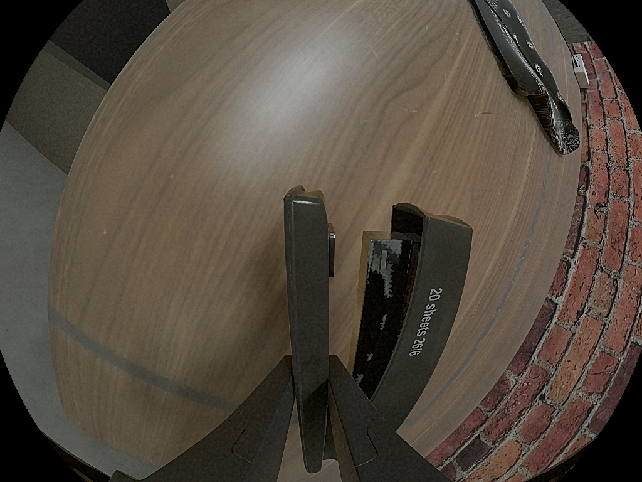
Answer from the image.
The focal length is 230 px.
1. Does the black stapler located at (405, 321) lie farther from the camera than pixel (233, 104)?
No
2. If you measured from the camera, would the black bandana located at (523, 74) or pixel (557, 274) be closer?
The black bandana located at (523, 74)
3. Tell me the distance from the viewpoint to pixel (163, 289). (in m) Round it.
0.13 metres
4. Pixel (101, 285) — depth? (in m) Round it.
0.11 metres
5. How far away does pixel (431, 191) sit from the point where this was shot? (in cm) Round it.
17 centimetres
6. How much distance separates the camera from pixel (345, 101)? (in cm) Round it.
14 centimetres
